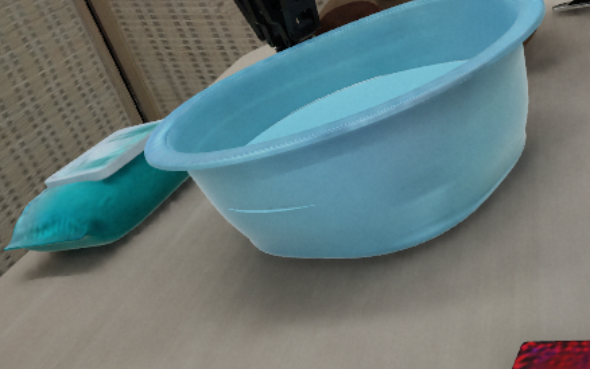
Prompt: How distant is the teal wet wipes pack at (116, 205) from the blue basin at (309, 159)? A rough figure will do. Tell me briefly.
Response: Around 27 centimeters.

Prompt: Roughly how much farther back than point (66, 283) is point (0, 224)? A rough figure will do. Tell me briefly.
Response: I'd say 52 centimeters.

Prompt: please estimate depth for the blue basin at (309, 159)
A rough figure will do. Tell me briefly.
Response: About 40 centimeters.

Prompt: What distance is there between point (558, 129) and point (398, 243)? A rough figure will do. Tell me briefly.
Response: approx 15 centimeters

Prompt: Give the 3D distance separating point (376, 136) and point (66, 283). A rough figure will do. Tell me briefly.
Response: approx 31 centimeters

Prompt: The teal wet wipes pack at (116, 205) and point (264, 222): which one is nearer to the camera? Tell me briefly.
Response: Point (264, 222) is in front.

